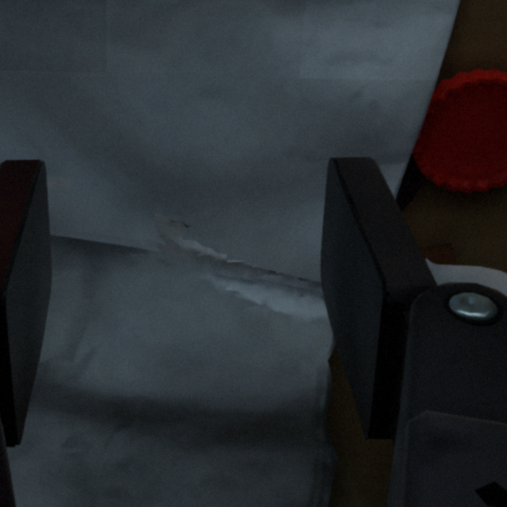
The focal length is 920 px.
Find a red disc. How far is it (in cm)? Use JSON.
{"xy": [473, 137], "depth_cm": 22.7}
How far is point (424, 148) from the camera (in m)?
0.23
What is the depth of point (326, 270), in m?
0.14
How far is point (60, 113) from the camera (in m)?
0.22
